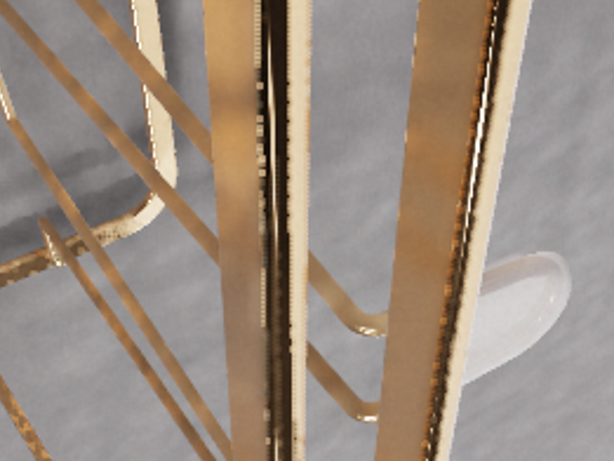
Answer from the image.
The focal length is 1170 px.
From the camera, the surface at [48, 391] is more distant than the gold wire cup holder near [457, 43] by 30cm.
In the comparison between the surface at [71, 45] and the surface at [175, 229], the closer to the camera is the surface at [71, 45].
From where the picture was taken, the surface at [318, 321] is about 41cm away.
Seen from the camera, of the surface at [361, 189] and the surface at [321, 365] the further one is the surface at [361, 189].
